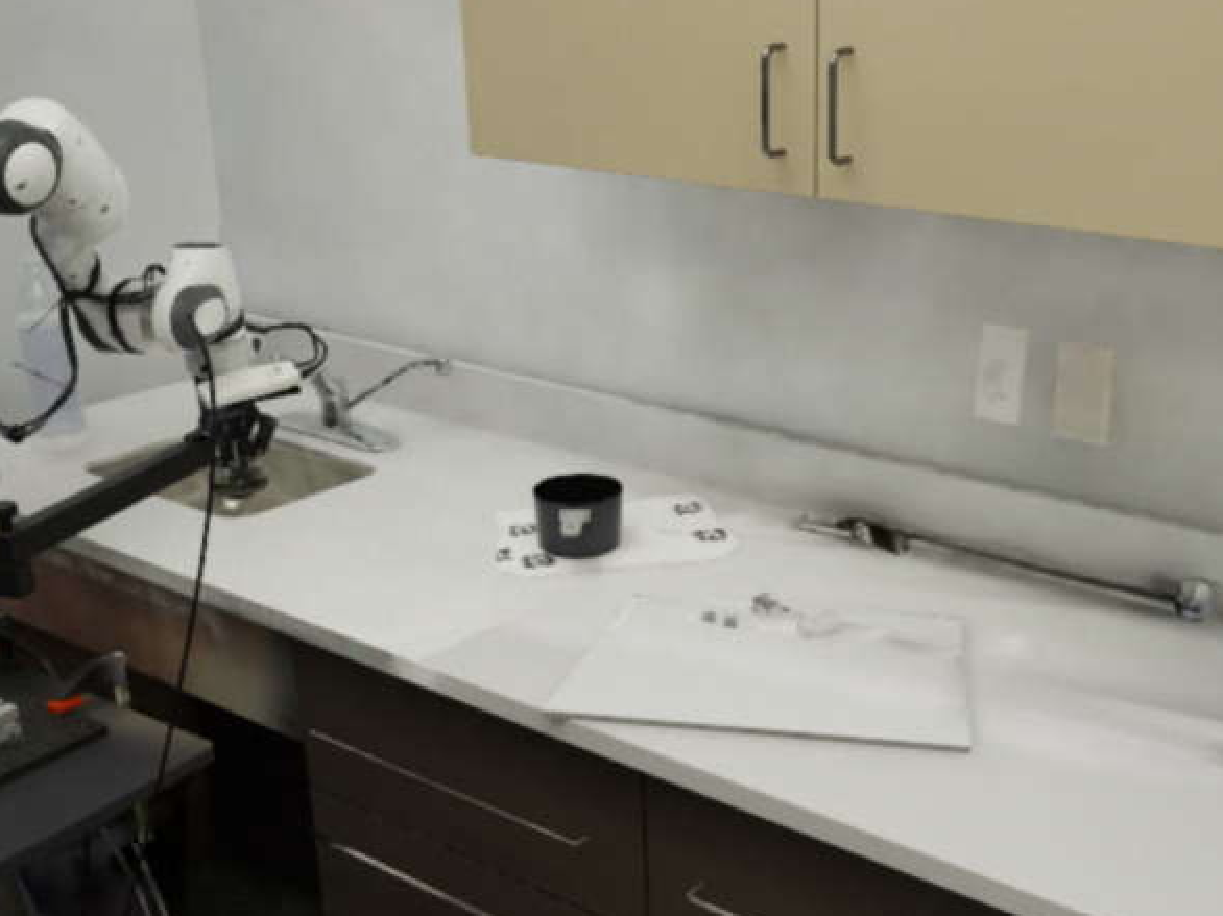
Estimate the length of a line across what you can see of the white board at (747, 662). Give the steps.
True span ≈ 40.9 cm
Edge pixels: (590, 649), (965, 681)
Span in pixels = √((965 - 590)² + (681 - 649)²) = 376 px
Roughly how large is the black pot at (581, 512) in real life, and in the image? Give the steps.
True span ≈ 10.8 cm
Edge pixels: (534, 516), (621, 516)
Span in pixels = 621 - 534 = 87 px
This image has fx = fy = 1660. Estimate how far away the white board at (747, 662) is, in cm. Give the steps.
Distance from the camera = focal length × true span / span in pixels = 1660 × 40.9 / 376 = 180.6 cm
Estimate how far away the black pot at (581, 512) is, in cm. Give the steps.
Distance from the camera = focal length × true span / span in pixels = 1660 × 10.8 / 87 = 206.1 cm
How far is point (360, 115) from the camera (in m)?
2.54
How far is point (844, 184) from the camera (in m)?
1.63
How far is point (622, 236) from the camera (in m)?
2.29
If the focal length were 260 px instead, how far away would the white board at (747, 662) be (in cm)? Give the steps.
Distance from the camera = focal length × true span / span in pixels = 260 × 40.9 / 376 = 28.3 cm
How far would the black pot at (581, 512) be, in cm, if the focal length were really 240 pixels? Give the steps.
Distance from the camera = focal length × true span / span in pixels = 240 × 10.8 / 87 = 29.8 cm
